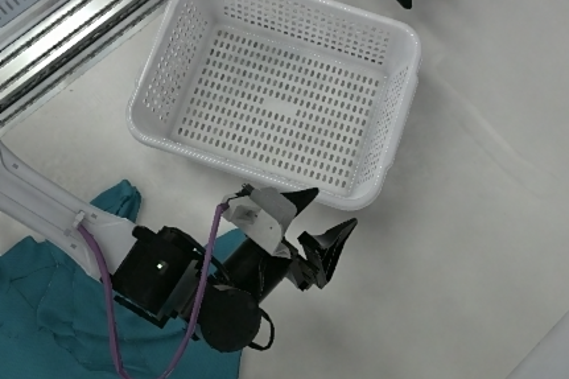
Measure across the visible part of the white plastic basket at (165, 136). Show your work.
Real size ~ 34.6 cm
Edge pixels: (150, 43), (403, 126)
Size in pixels = sqrt((403 - 150)**2 + (126 - 43)**2) = 266 px
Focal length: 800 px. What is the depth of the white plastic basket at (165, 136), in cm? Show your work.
Distance from the camera = focal length * real size / size in pixels = 800 * 34.6 / 266 = 104.1 cm
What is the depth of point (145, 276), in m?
0.772
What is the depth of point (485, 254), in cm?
108.1
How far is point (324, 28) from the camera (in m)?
1.111
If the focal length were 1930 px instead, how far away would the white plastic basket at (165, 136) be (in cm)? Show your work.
Distance from the camera = focal length * real size / size in pixels = 1930 * 34.6 / 266 = 251.0 cm
